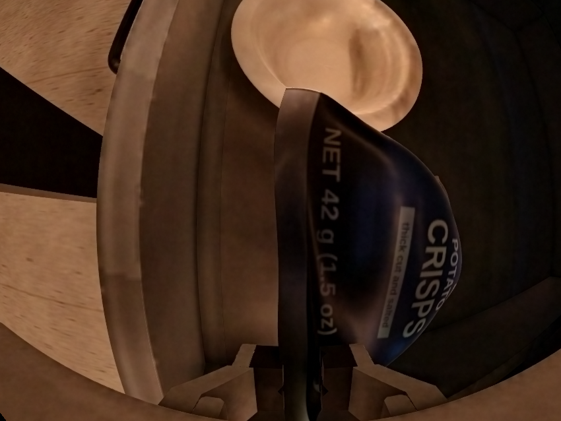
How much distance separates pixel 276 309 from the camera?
0.599 feet

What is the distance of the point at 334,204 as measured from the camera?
0.078 m

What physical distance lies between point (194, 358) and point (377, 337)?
0.122m

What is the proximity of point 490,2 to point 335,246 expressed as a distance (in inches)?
20.63

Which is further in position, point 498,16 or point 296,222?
point 498,16

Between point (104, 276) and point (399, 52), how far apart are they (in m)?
0.239

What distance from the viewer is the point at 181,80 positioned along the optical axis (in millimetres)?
110

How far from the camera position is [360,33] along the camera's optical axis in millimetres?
183

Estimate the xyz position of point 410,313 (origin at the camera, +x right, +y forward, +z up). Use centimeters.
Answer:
(4.8, 8.1, -3.9)

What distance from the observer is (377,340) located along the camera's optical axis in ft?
0.264

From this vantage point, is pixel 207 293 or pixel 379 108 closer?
pixel 379 108

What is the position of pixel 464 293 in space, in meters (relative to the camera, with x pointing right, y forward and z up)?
(0.193, 0.212, -0.093)

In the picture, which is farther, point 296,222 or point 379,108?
point 379,108

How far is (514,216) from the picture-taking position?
22.9 centimetres

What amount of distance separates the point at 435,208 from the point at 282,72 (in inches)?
6.40

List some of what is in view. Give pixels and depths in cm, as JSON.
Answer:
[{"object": "blue chip bag", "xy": [346, 223], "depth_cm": 7.7}]

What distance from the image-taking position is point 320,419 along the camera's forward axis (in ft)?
0.368

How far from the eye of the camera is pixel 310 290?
78 mm
